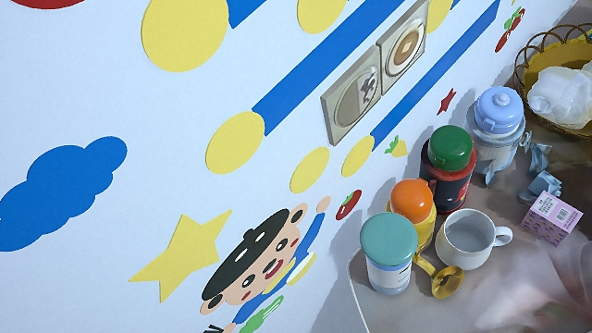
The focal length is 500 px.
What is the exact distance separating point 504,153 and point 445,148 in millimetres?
168

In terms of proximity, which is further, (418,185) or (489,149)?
(489,149)

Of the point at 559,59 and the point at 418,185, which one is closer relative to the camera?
the point at 418,185

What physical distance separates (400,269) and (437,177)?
16.3 centimetres

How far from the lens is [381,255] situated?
70.2 centimetres

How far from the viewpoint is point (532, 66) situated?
98.0 centimetres

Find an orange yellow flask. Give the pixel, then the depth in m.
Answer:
[427,228], 0.802 m

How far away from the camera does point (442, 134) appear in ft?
2.54

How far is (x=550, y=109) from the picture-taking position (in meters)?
0.86

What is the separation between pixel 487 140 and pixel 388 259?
0.30m

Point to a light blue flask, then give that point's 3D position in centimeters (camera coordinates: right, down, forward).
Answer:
[499, 155], at (35.2, -1.8, 87.3)

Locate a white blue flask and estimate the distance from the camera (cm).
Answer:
(390, 287), 81.5 cm

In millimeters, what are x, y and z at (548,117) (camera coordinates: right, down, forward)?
(442, -85, 884)

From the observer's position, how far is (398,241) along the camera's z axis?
0.71 meters

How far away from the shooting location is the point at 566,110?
0.85 meters

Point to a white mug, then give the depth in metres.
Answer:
[454, 244], 0.882 metres

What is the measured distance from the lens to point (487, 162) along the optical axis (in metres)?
0.90

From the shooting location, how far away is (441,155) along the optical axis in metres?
0.77

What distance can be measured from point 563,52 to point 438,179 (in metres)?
0.43

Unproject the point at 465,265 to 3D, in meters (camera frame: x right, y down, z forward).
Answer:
(0.281, 0.165, 0.834)

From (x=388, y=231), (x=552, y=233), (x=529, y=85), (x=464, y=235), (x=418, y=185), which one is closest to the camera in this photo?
(x=388, y=231)
